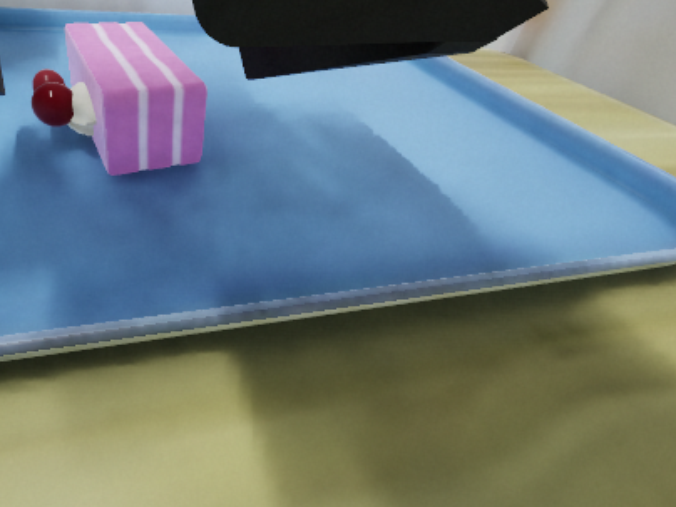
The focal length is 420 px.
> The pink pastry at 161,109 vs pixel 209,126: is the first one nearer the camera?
Yes
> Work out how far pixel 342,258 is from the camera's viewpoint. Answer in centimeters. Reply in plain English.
Roughly 11.0 cm from the viewpoint.
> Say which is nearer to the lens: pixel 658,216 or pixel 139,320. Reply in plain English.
That's pixel 139,320.
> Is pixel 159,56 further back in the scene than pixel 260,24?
Yes
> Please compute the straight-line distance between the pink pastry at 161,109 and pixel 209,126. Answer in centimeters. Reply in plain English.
~4.2 cm
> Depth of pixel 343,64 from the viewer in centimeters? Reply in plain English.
Somewhere near 10.8 cm.
